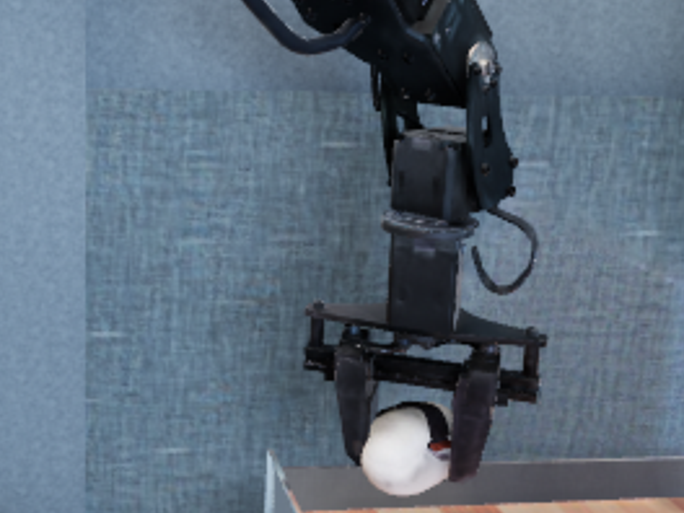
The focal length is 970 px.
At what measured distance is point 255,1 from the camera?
1.061 ft

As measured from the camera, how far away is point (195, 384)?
0.519 meters

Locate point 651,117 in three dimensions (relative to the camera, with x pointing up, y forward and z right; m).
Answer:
(0.077, 0.551, 0.165)

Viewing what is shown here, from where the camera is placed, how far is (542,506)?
0.510 metres

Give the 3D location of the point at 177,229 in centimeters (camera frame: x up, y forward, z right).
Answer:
(1.4, 49.6, -8.7)

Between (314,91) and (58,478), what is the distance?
247 millimetres

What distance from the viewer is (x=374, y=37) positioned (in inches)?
14.50

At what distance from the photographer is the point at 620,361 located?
582 millimetres

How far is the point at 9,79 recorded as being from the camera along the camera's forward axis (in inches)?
17.94

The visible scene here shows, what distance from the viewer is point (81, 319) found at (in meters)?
0.494

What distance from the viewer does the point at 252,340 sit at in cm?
52.2

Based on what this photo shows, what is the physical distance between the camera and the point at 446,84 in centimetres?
37.7

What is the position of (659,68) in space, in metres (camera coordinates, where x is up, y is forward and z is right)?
(0.103, 0.548, 0.169)

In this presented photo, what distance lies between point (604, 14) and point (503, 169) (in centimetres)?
16.3

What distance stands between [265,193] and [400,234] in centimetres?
12.1
